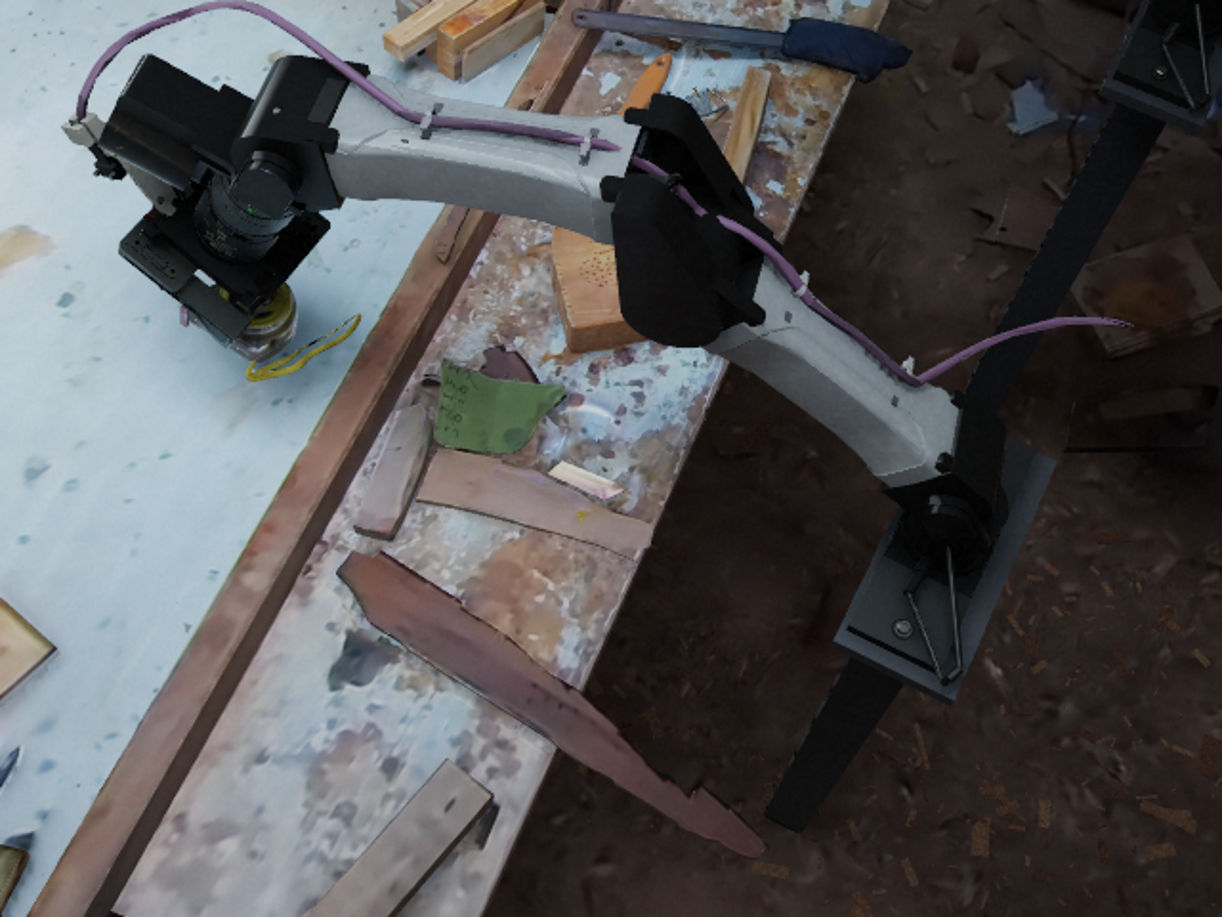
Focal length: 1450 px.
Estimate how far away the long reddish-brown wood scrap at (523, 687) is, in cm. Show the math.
Actual size: about 37.1 cm
Opposite edges: (343, 563), (763, 851)
Size in the image = sqrt((763 - 343)^2 + (851 - 563)^2) = 509 px
Distance = focal length * actual size / size in the image = 1450 * 37.1 / 509 = 105.7 cm
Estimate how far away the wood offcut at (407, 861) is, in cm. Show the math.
Actual size: about 4.4 cm
Opposite edges: (378, 835), (427, 879)
Size in the image = sqrt((427 - 378)^2 + (879 - 835)^2) = 66 px
Distance = focal length * actual size / size in the image = 1450 * 4.4 / 66 = 96.7 cm
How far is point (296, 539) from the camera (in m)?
1.05
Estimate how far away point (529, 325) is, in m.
1.20
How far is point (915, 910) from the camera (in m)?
1.78
